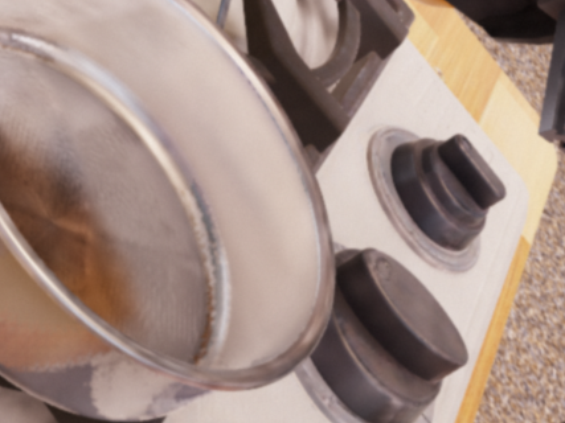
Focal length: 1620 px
Input: Please tell me the depth of the silver metal pan as seen from the camera.
Output: 32.7 cm from the camera.
Input: The stove knob near (449, 192) — how wide is it in reality?
Output: About 2.8 cm.
Input: Where along the depth axis is the stove knob near (449, 192), counting from the camera?
Output: I'd say 46.0 cm.
